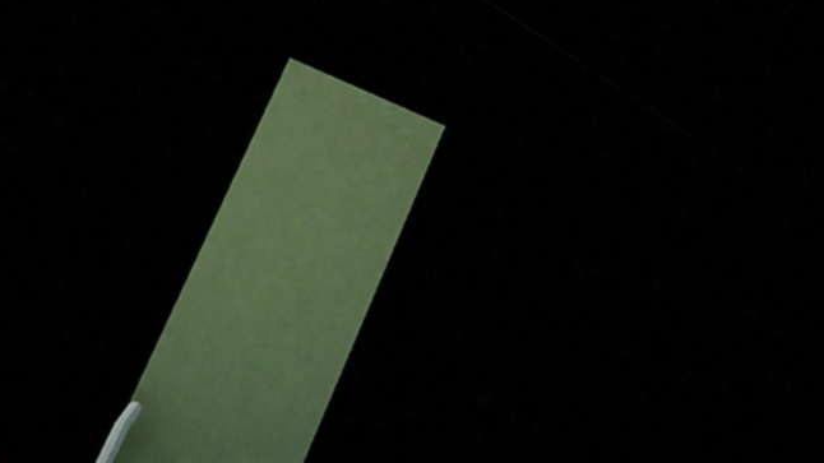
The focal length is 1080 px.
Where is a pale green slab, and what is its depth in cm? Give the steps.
Location: (353, 146)
Edge pixels: (196, 257), (359, 329)
Span in the image = sqrt((359 - 196)^2 + (329 - 257)^2) = 178 px
True span: about 5.3 cm
Distance from the camera = focal length * true span / span in the image = 1080 * 5.3 / 178 = 32.2 cm
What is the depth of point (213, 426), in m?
0.308
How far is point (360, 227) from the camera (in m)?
0.332
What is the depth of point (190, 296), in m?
0.316
